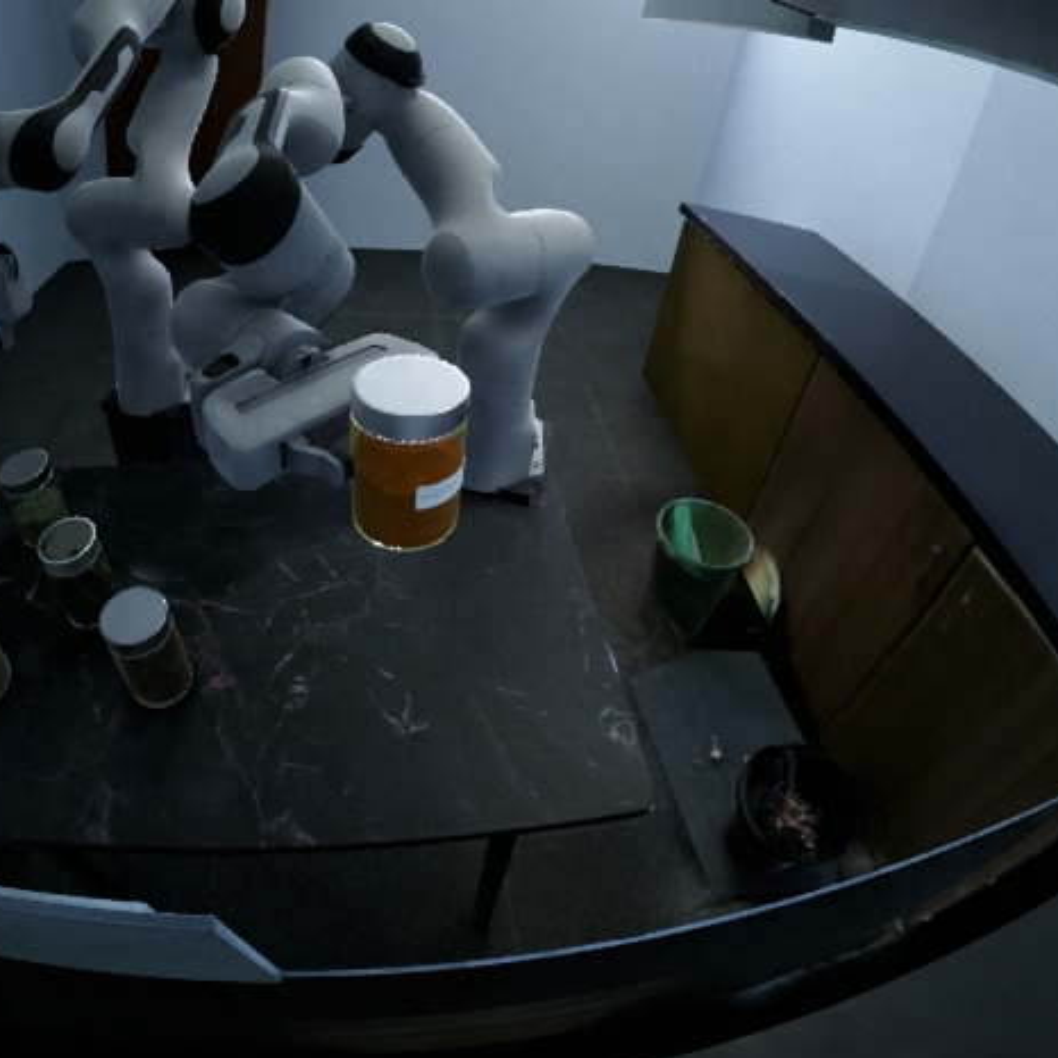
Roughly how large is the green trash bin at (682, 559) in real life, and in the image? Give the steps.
Physical size ≈ 37.8 cm
Edges: (683, 640), (711, 502)
Size in pixels = sqrt((711 - 683)^2 + (640 - 502)^2) = 141 px
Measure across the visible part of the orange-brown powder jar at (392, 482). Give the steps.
Physical size ≈ 7.4 cm
Edges: (352, 480), (460, 486)
Size in pixels = sqrt((460 - 352)^2 + (486 - 480)^2) = 108 px
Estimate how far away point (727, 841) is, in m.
1.379
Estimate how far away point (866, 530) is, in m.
1.493
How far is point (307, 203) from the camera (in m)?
0.471
